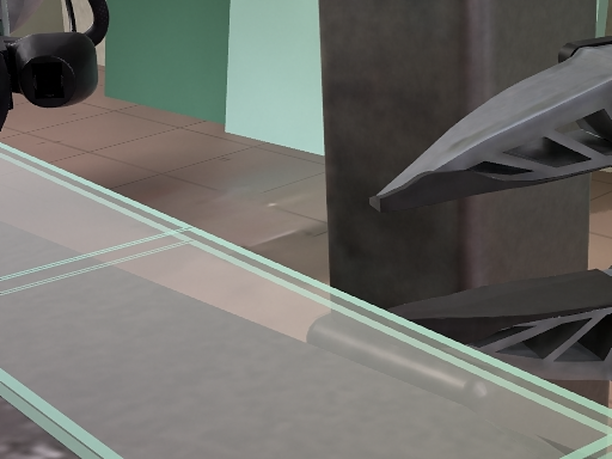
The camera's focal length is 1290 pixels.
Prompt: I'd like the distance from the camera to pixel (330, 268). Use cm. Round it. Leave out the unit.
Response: 65

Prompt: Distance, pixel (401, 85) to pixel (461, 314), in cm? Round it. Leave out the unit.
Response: 27

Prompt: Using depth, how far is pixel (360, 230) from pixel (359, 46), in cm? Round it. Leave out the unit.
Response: 9

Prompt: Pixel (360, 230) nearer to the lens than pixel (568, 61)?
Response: no

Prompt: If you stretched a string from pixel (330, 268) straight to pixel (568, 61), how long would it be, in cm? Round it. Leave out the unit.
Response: 33

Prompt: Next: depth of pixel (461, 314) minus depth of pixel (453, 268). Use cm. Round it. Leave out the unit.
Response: -27

